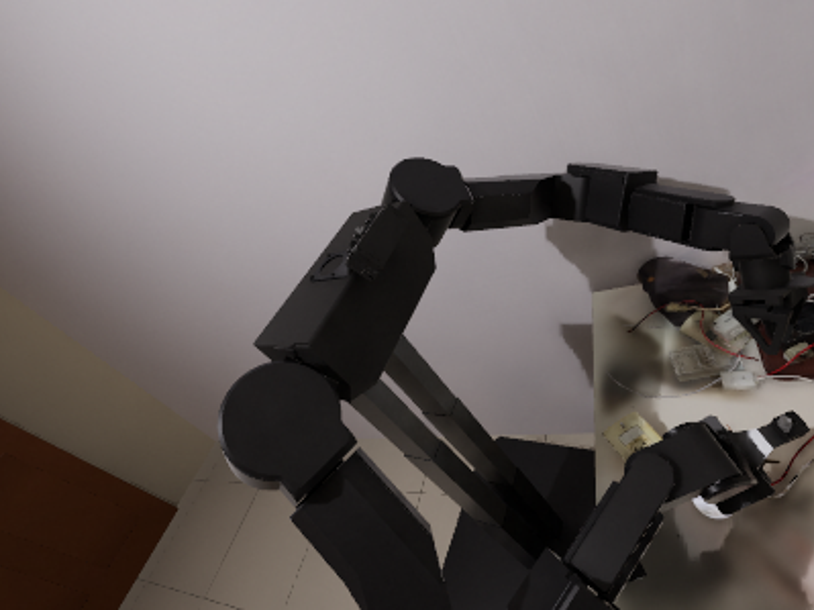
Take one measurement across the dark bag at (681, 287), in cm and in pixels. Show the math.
Real size ≈ 14.8 cm
Endpoints: (670, 322), (689, 263)
Size in pixels = √((689 - 670)² + (322 - 263)²) = 62 px
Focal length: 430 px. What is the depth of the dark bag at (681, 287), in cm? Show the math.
Distance = focal length · real size / size in pixels = 430 · 14.8 / 62 = 102.6 cm
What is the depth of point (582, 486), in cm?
130.3
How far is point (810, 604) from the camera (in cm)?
57.4
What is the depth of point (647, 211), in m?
0.71
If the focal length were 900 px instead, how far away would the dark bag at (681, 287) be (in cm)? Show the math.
Distance = focal length · real size / size in pixels = 900 · 14.8 / 62 = 214.8 cm
